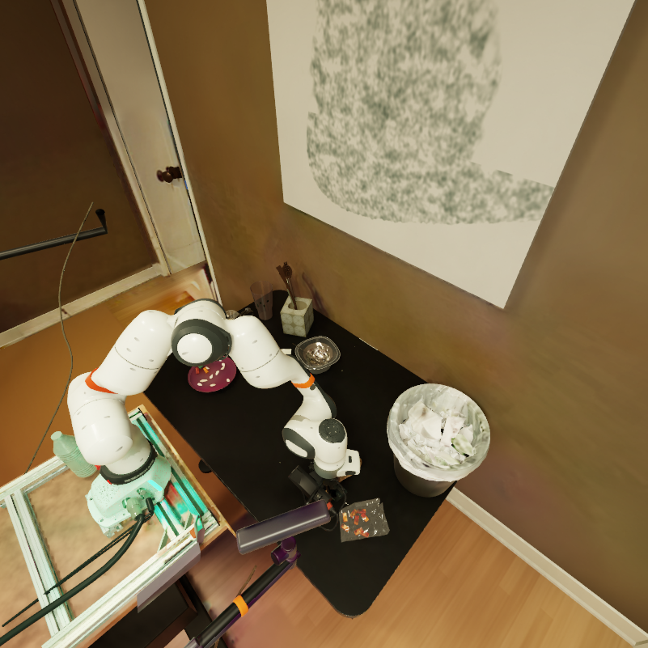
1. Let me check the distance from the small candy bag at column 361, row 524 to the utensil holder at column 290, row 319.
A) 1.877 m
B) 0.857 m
B
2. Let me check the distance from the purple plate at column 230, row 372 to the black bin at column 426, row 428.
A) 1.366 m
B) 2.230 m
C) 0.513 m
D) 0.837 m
D
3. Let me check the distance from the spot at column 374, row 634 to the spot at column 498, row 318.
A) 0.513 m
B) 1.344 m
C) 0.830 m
B
